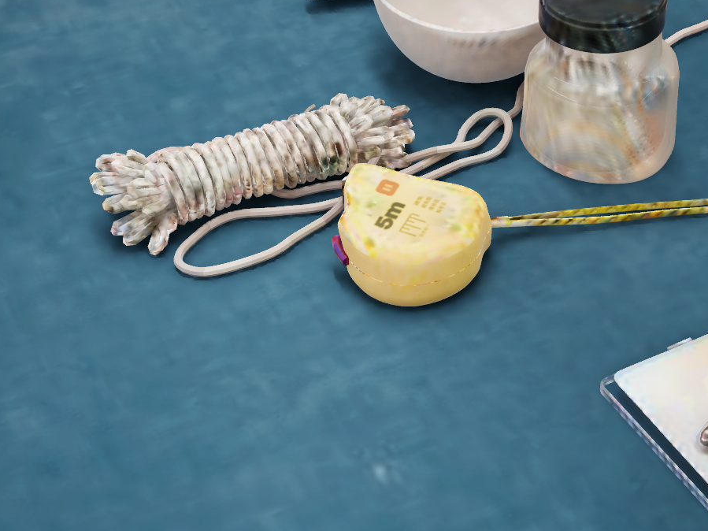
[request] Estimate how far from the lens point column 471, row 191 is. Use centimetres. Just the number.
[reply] 83.9
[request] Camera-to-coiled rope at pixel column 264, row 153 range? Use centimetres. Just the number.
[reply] 87.2
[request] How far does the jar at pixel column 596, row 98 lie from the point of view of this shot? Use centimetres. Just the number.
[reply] 85.9
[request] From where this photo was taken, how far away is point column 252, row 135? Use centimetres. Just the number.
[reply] 87.6
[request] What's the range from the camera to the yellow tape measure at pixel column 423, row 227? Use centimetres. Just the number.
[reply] 82.0
